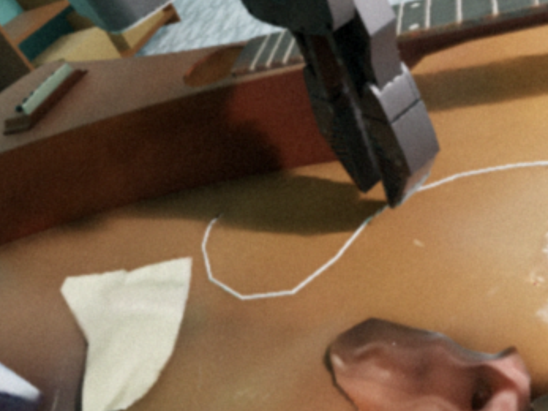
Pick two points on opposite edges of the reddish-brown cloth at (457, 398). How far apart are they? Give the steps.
Actual size: about 9.3 cm
Opposite edges: (336, 382), (530, 408)
Apparent size = sqrt((530 - 336)^2 + (408 - 382)^2) = 196 px
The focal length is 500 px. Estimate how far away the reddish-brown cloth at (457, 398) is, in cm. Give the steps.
Depth = focal length * actual size / apparent size = 500 * 9.3 / 196 = 23.7 cm
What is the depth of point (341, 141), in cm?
31.9
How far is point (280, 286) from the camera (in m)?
0.327
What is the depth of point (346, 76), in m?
0.260
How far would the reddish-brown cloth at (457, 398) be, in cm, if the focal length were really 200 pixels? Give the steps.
Depth = focal length * actual size / apparent size = 200 * 9.3 / 196 = 9.5 cm
